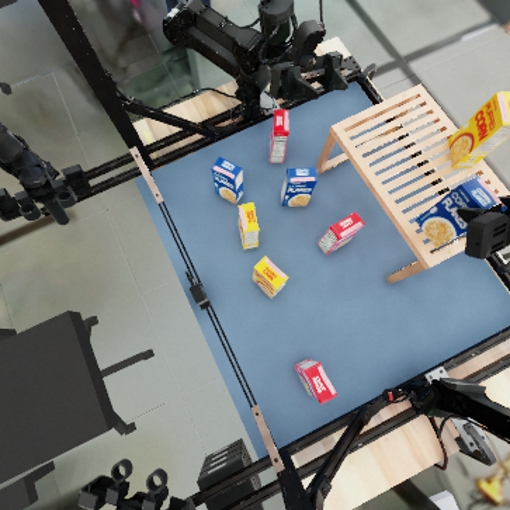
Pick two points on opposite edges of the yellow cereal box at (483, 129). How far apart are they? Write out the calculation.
True size ≈ 8.0 cm
Opposite edges: (473, 116), (498, 146)
Size in the image = √((498 - 473)² + (146 - 116)²) = 39 px
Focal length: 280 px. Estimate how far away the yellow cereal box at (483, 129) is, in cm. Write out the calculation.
Distance from the camera = focal length × true size / size in the image = 280 × 8.0 / 39 = 57.4 cm
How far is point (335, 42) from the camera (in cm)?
92.8
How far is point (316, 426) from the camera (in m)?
0.675
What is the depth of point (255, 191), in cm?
81.7
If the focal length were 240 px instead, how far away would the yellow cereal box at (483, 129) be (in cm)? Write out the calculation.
Distance from the camera = focal length × true size / size in the image = 240 × 8.0 / 39 = 49.2 cm
